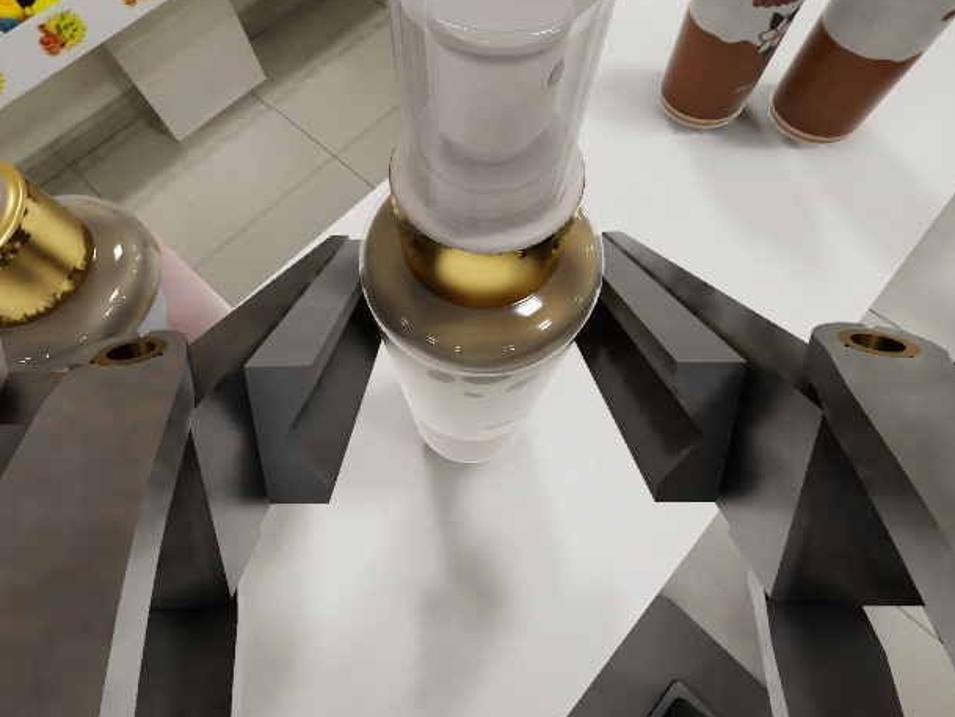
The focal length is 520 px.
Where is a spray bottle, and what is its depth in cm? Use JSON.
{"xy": [493, 369], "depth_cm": 8.2}
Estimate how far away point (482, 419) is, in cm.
11.7
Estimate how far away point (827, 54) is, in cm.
21.4
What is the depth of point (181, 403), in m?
0.041
